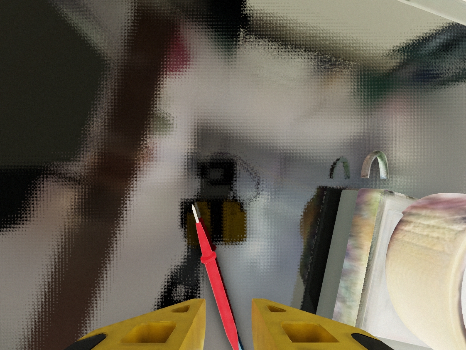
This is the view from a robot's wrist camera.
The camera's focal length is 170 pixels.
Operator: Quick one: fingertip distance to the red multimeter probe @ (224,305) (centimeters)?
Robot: 5.5 centimeters
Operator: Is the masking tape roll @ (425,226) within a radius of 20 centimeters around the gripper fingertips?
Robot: Yes
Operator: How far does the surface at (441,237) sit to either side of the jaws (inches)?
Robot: 3.9 inches to the right
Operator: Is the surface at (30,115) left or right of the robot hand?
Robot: Left
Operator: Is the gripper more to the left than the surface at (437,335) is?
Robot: Yes
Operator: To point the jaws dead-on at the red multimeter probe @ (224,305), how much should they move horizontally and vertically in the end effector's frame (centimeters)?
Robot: 0.2 centimeters to the left, 3.3 centimeters down
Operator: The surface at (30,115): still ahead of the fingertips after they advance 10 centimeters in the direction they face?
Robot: No
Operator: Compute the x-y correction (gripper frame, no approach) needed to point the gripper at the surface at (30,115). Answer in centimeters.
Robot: 14.0 centimeters to the left, 9.6 centimeters up
